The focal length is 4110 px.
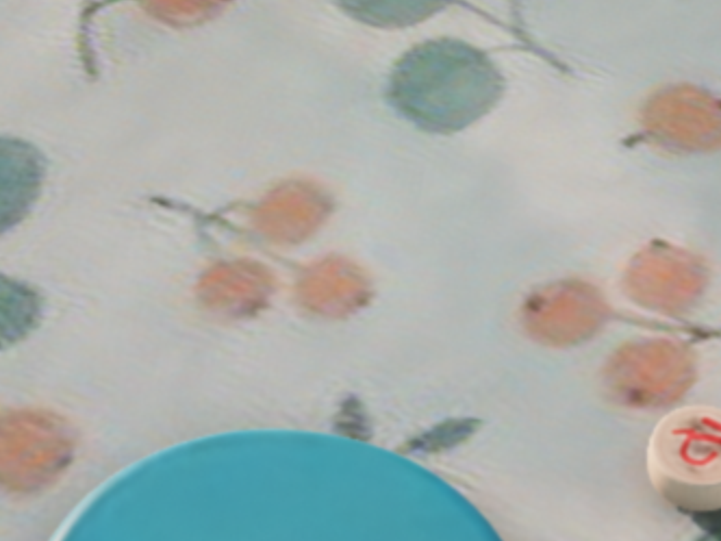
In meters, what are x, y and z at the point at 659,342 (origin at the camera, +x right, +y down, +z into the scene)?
(0.073, 0.017, 1.002)

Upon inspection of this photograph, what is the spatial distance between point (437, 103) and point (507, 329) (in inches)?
2.96

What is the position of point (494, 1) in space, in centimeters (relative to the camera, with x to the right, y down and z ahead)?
(3.5, -7.0, 107.3)

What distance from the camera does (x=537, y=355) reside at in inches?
39.35

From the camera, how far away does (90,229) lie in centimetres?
102.3

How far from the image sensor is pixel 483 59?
1.060 m

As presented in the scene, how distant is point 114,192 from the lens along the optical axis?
1.031m

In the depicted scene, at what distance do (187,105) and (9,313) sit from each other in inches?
3.14

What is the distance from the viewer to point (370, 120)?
104.7 centimetres

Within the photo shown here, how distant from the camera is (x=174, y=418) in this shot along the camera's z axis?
3.237 feet

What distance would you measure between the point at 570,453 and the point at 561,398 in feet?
0.054

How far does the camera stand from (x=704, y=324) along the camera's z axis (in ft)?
3.299

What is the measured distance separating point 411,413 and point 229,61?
0.400 ft

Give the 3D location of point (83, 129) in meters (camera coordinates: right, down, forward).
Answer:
(-0.070, -0.036, 1.044)

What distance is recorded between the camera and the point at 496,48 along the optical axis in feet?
3.485

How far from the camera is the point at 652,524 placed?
96.7cm
